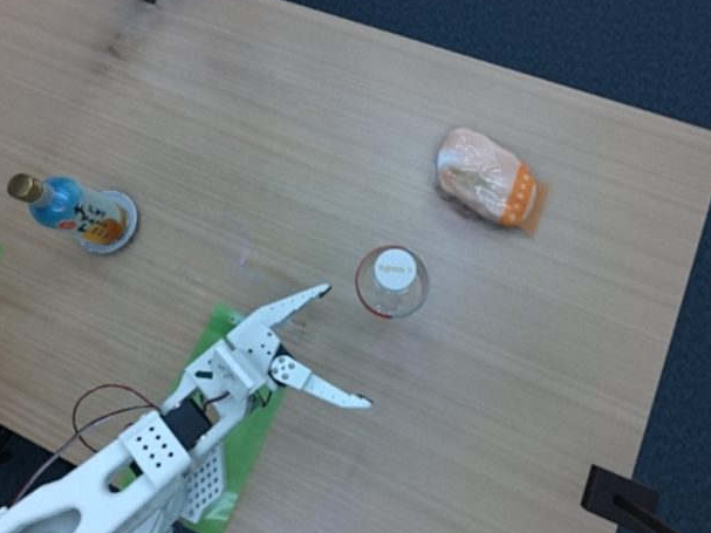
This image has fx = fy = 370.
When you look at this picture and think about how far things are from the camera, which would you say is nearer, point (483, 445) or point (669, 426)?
point (483, 445)

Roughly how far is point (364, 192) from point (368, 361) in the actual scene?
about 226 millimetres

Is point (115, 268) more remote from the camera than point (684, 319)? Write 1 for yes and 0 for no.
0

